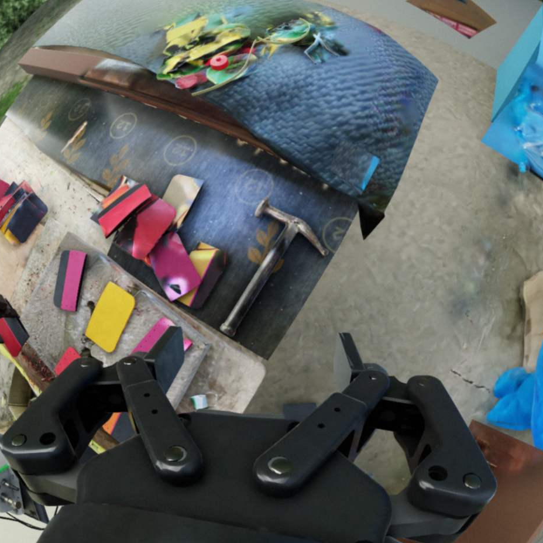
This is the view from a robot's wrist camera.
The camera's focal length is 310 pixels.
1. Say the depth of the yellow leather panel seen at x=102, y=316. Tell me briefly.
I'd estimate 19.0 in.
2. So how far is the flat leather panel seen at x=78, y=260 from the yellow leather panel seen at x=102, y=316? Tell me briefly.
They're about 4.8 in apart.
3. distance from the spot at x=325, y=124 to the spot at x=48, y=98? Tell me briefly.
~32.5 in
